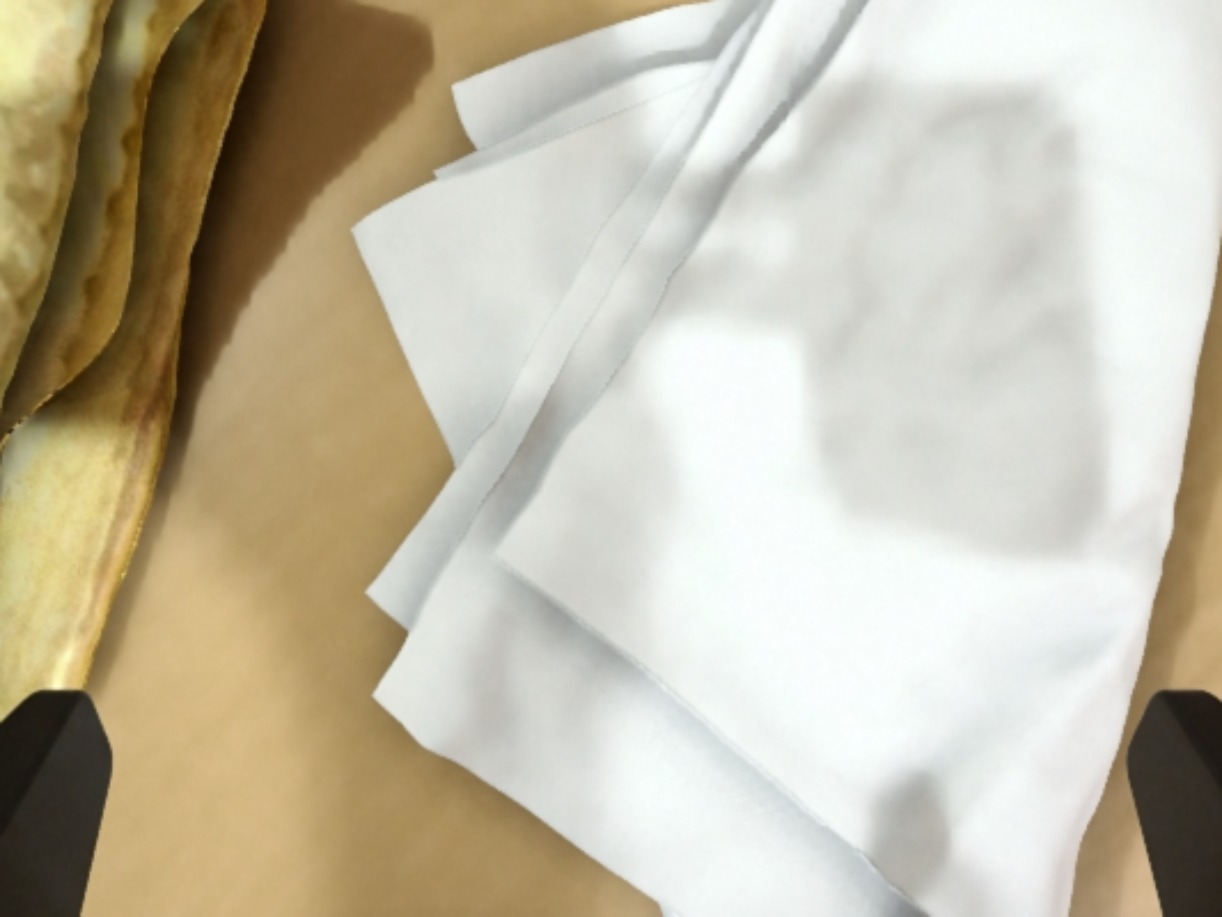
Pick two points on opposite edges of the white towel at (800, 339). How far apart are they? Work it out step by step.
Physical size ~ 15.3 cm
Edge pixels: (369, 273), (1192, 400)
Size in the image = sqrt((1192 - 369)**2 + (400 - 273)**2) = 833 px
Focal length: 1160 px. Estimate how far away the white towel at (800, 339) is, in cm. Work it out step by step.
Distance = focal length * physical size / size in the image = 1160 * 15.3 / 833 = 21.3 cm
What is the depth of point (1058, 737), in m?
0.19
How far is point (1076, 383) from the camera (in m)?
0.20
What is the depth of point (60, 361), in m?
0.22
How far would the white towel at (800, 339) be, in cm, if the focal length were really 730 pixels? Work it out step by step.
Distance = focal length * physical size / size in the image = 730 * 15.3 / 833 = 13.4 cm
